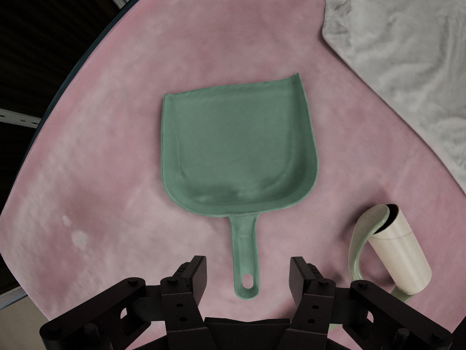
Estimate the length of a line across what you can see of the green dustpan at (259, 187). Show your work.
Physical size: about 12.6 cm
Endpoints: (173, 201), (317, 179)
Apparent size = sqrt((317 - 173)^2 + (201 - 179)^2) = 146 px
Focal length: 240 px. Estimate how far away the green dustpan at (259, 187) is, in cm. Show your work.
Distance from the camera = focal length * physical size / apparent size = 240 * 12.6 / 146 = 20.7 cm
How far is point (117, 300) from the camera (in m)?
0.079
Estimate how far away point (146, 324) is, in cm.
9.3
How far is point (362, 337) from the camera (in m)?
0.076
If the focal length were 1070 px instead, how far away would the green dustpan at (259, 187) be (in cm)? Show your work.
Distance from the camera = focal length * physical size / apparent size = 1070 * 12.6 / 146 = 92.3 cm
